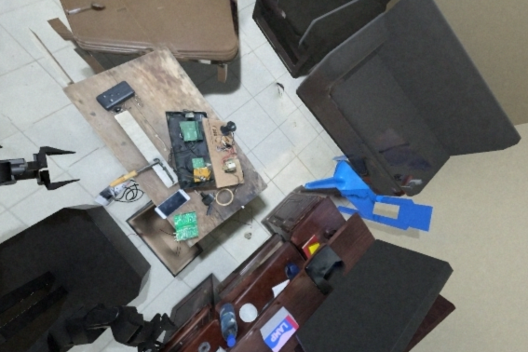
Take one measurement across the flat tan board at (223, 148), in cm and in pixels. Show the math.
Actual size ~ 35.1 cm
Opposite edges: (218, 120), (230, 185)
Size in the image = sqrt((230 - 218)**2 + (185 - 120)**2) = 66 px
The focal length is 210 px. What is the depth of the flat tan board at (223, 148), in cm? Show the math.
Depth = focal length * actual size / size in the image = 210 * 35.1 / 66 = 111.7 cm
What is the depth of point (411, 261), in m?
0.779
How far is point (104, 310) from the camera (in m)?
0.773
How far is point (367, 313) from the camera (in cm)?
70.9
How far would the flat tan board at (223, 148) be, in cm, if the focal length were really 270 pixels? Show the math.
Depth = focal length * actual size / size in the image = 270 * 35.1 / 66 = 143.6 cm
